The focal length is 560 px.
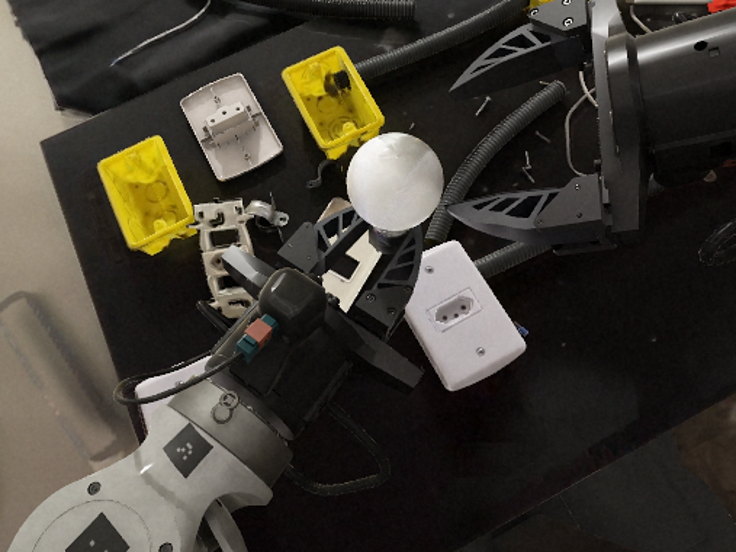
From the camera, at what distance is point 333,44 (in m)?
0.64

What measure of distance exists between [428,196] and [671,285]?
33.0 centimetres

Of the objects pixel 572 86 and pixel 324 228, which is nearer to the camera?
pixel 324 228

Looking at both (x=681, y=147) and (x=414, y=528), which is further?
(x=414, y=528)

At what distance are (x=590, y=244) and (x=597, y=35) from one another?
11.8cm

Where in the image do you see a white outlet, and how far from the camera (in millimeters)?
[452,295], 485 millimeters

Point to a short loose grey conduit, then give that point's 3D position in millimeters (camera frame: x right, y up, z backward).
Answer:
(533, 106), at (171, 176, -575)

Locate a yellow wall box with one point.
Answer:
(353, 116)

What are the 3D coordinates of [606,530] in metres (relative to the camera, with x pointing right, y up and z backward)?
(0.466, -0.498, -1.129)

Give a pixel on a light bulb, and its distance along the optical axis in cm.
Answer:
[405, 192], 31.5 cm

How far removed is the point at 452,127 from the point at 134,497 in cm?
47.1

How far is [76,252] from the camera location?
0.57m

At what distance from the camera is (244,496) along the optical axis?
0.29m

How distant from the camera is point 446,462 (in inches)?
19.42

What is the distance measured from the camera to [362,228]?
0.40m

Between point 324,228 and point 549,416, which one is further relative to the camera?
point 549,416

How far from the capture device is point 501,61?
0.34 m

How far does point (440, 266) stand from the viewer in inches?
19.46

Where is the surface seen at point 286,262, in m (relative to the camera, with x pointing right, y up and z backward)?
(-0.052, 0.009, -0.358)

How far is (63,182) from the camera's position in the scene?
59.7 centimetres

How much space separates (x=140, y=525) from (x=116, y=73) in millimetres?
571
